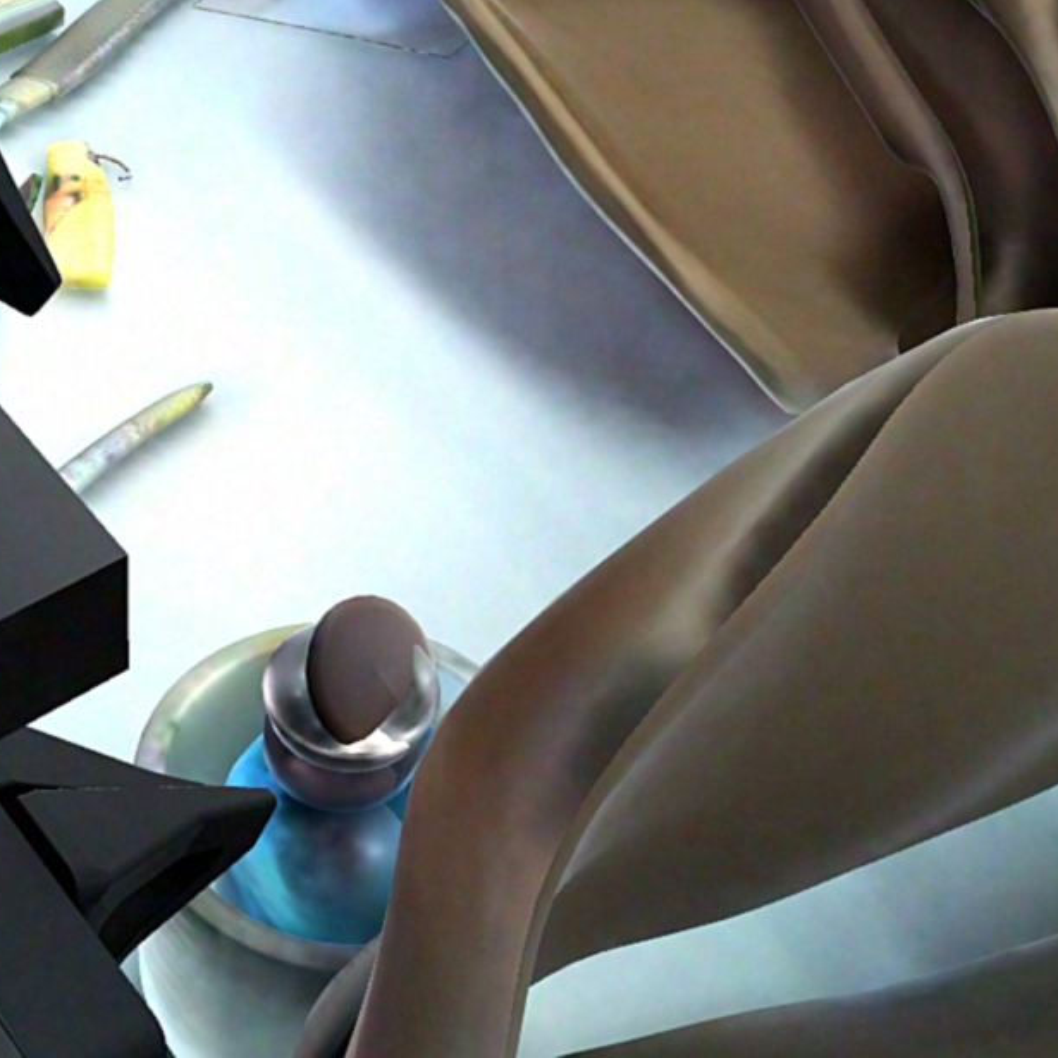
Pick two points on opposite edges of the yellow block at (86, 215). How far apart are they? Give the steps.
Actual size ~ 2.4 cm
Edges: (43, 212), (113, 217)
Size in the image = sqrt((113 - 43)**2 + (217 - 212)**2) = 70 px
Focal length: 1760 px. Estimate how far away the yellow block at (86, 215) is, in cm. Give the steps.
Depth = focal length * actual size / size in the image = 1760 * 2.4 / 70 = 60.3 cm
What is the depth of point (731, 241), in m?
0.569
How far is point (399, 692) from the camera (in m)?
0.369
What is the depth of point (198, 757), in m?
0.416
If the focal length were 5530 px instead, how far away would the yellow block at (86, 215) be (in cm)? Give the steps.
Depth = focal length * actual size / size in the image = 5530 * 2.4 / 70 = 189.6 cm
